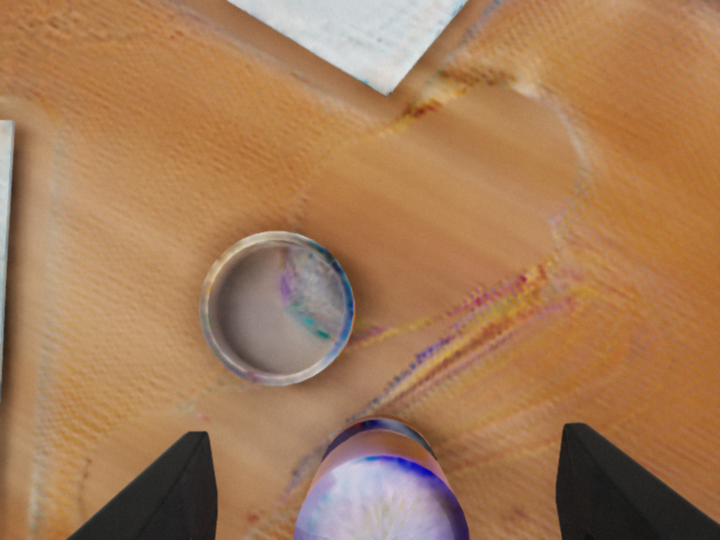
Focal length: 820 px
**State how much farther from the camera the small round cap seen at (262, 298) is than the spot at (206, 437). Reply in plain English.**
Subtracting the depth of the spot at (206, 437) from that of the small round cap seen at (262, 298) gives 0.040 m.

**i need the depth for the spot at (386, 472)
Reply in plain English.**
The spot at (386, 472) appears at a camera distance of 0.097 m.

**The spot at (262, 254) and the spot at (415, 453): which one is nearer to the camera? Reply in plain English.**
From the camera's viewpoint, the closer of the spot at (262, 254) and the spot at (415, 453) is the spot at (415, 453).

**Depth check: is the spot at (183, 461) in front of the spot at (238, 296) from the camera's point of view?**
Yes.

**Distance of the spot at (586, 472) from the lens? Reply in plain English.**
The depth of the spot at (586, 472) is 0.101 m.

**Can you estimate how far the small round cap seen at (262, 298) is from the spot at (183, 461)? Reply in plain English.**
The segment joining the spot at (183, 461) and the small round cap seen at (262, 298) has a length of 0.055 m.

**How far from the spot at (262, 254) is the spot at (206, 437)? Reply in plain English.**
The spot at (262, 254) lies at a distance from the spot at (206, 437) of about 0.048 m.

